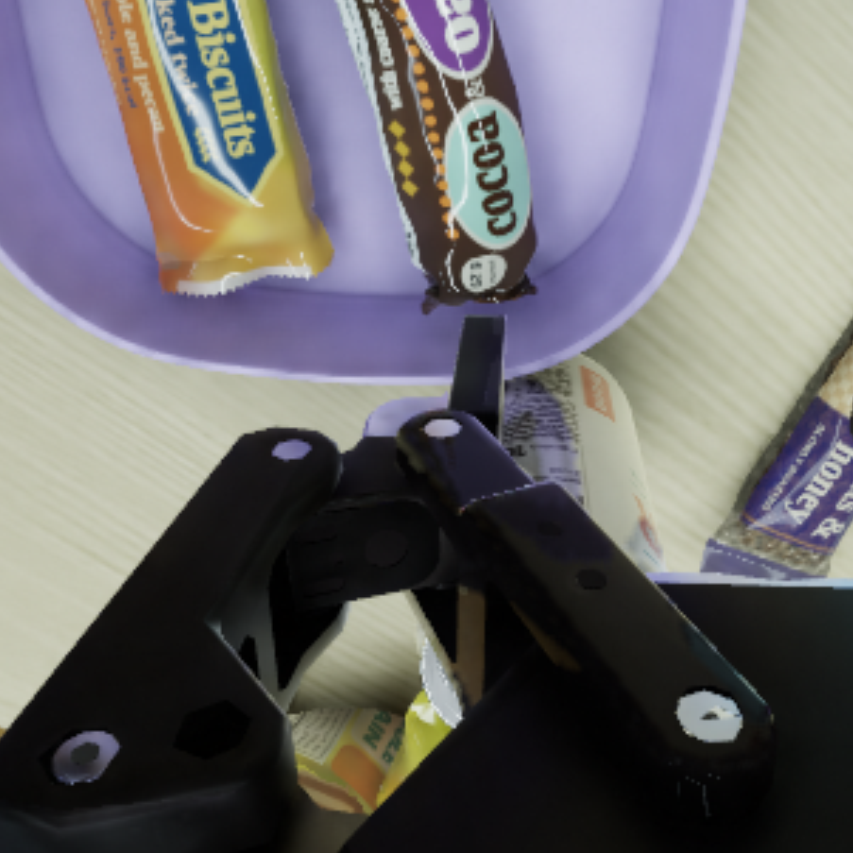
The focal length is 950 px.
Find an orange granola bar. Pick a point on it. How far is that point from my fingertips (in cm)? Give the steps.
Where the fingertips would meet: pixel (675, 361), depth ≈ 17.2 cm
Orange granola bar: pixel (213, 41), depth ≈ 21.0 cm
Forward = object depth - fingertip depth = 21.0 - 17.2 = 3.8 cm
Right of the fingertips ≈ -9.6 cm
Down from the fingertips ≈ -7.2 cm
Straight-line distance = sqrt(forward^2 + right^2 + down^2) = sqrt(3.8^2 + (-9.6)^2 + (-7.2)^2) = 12.6 cm
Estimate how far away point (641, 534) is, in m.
0.21
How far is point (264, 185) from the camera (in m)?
0.23
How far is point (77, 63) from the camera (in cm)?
23.8
